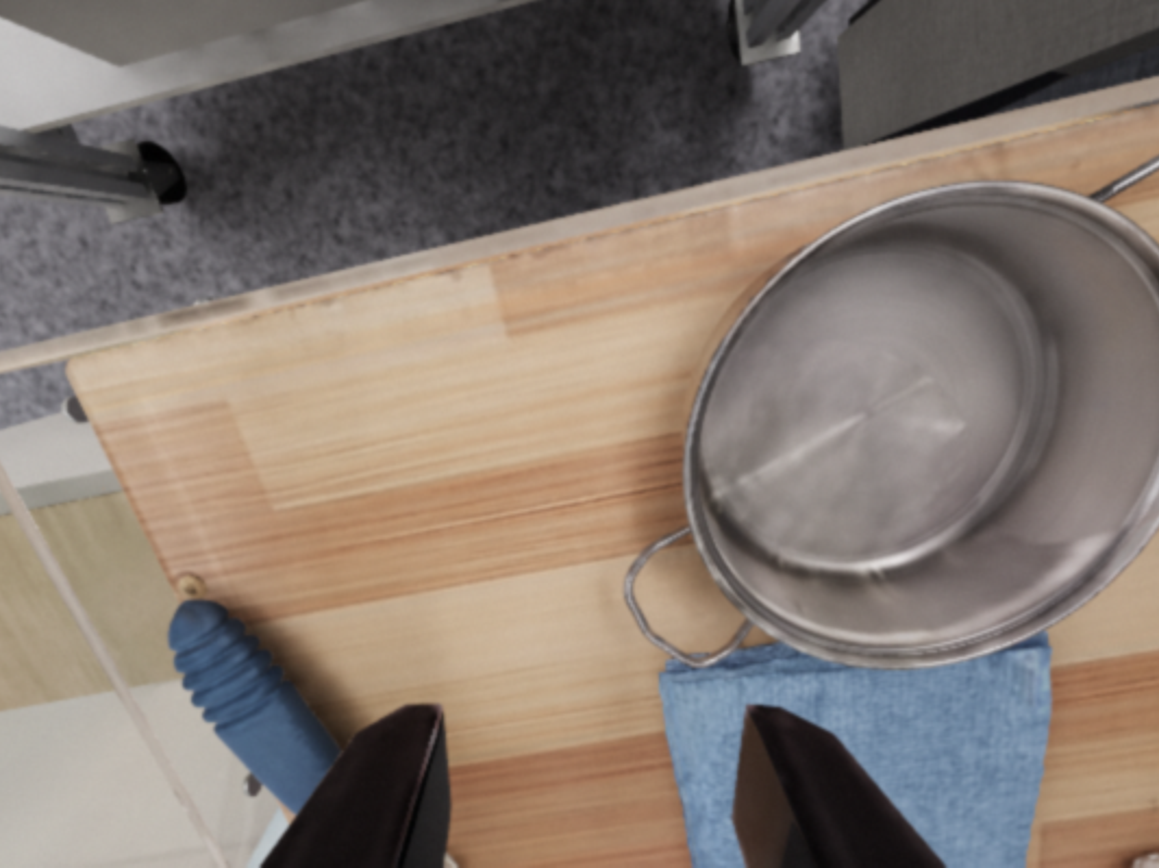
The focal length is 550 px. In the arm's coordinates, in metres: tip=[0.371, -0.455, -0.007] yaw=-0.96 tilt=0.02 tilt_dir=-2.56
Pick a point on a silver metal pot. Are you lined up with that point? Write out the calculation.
Silver metal pot: at (851, 503)
Going straight down, the gripper lands at: (587, 548)
Offset right in the picture ≈ 0.067 m
Offset up in the picture ≈ 0.014 m
Picture right, in the arm's axes = (cos(yaw), sin(yaw)) = (cos(-0.96), sin(-0.96)) = (0.574, -0.819)
Picture up, in the arm's axes = (-sin(yaw), cos(yaw)) = (0.819, 0.574)
Move = offset right × picture right + offset up × picture up = 0.067 × (0.574, -0.819) + 0.014 × (0.819, 0.574) = (0.050, -0.047) m
New position = tip + move = (0.371, -0.455) + (0.050, -0.047) = (0.421, -0.502) m
Distance to move = √(0.050² + (-0.047)²) = 0.069 m
Lined up (within 0.02 m)? 0.069 ≥ 0.02, so no
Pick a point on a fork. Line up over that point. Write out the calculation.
Fork: at (233, 682)
Going straight down, the gripper lands at: (587, 548)
Offset right in the picture ≈ -0.090 m
Offset up in the picture ≈ -0.030 m
Picture right, in the arm's axes = (cos(yaw), sin(yaw)) = (cos(-0.96), sin(-0.96)) = (0.574, -0.819)
Picture up, in the arm's axes = (-sin(yaw), cos(yaw)) = (0.819, 0.574)
Move = offset right × picture right + offset up × picture up = -0.090 × (0.574, -0.819) + (-0.030) × (0.819, 0.574) = (-0.076, 0.056) m
New position = tip + move = (0.371, -0.455) + (-0.076, 0.056) = (0.295, -0.399) m
Distance to move = √((-0.076)² + 0.056²) = 0.094 m
Lined up to begin with (within 0.02 m)? 0.094 ≥ 0.02, so no
